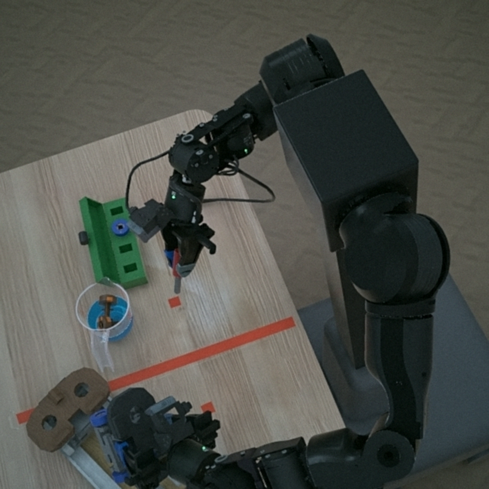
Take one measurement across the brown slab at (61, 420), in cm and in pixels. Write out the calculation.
Real size ~ 14.3 cm
Edges: (37, 445), (103, 379)
Size in pixels = sqrt((103 - 37)**2 + (445 - 379)**2) = 93 px
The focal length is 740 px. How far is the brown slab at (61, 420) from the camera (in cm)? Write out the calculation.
Depth = focal length * real size / size in pixels = 740 * 14.3 / 93 = 113.8 cm
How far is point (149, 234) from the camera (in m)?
1.100
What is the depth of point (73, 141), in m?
2.456
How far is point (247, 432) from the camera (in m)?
1.226
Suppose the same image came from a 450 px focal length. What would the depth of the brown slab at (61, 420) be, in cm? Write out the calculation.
Depth = focal length * real size / size in pixels = 450 * 14.3 / 93 = 69.2 cm
